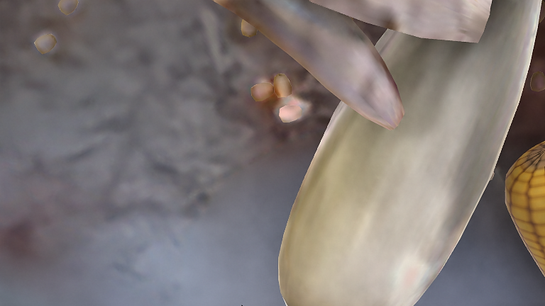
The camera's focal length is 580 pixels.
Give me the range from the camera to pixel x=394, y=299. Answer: 206 mm
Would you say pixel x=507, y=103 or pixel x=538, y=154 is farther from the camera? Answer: pixel x=538, y=154
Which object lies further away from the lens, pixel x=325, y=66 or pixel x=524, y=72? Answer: pixel x=524, y=72
